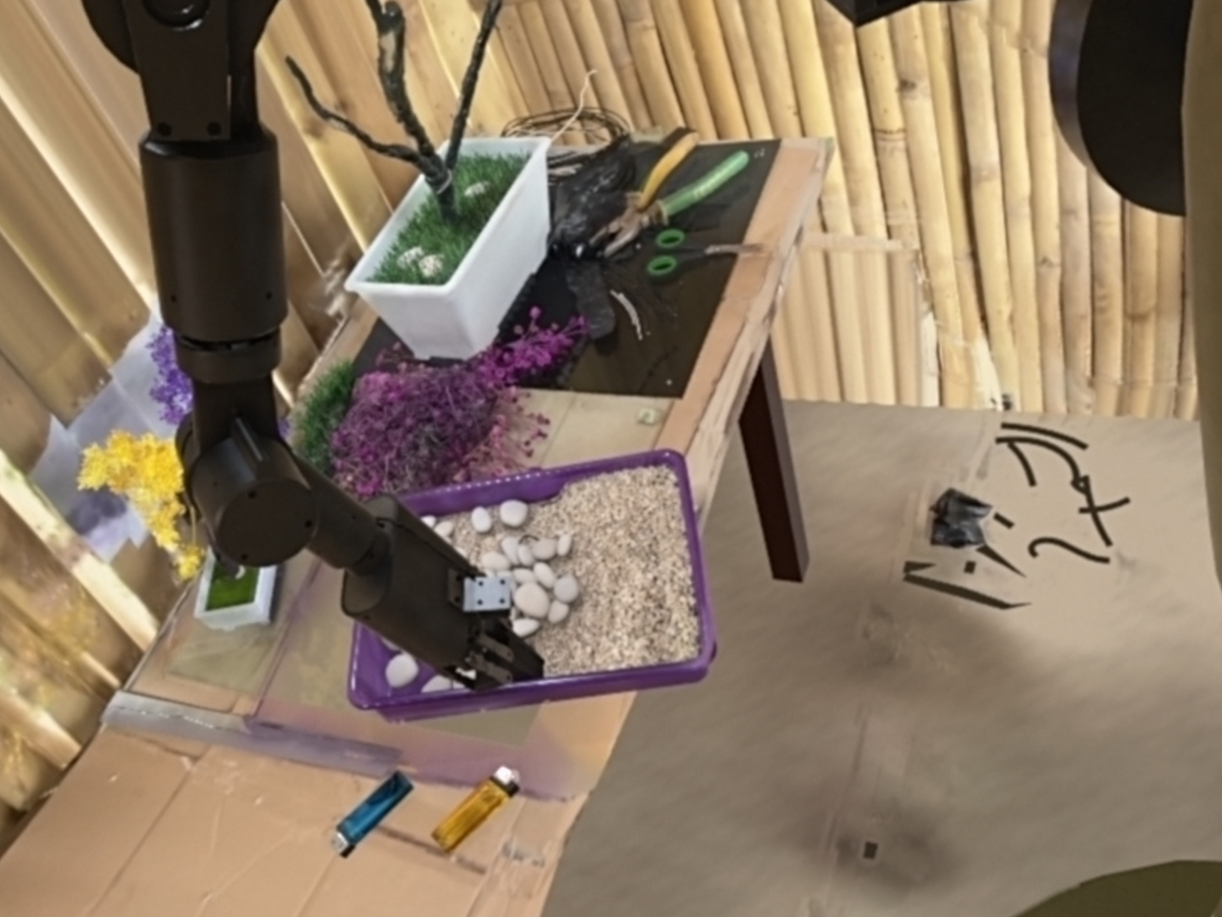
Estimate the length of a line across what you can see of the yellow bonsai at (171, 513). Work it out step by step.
True size ≈ 22.3 cm
Opposite edges: (107, 441), (269, 622)
Size in pixels = √((269 - 107)² + (622 - 441)²) = 243 px
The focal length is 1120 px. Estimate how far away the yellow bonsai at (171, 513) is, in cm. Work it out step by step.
Depth = focal length × true size / size in pixels = 1120 × 22.3 / 243 = 102.8 cm
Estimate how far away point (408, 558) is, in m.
0.774
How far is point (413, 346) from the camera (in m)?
1.234
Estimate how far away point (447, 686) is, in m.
0.960
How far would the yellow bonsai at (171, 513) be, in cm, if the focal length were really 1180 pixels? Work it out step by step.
Depth = focal length × true size / size in pixels = 1180 × 22.3 / 243 = 108.3 cm
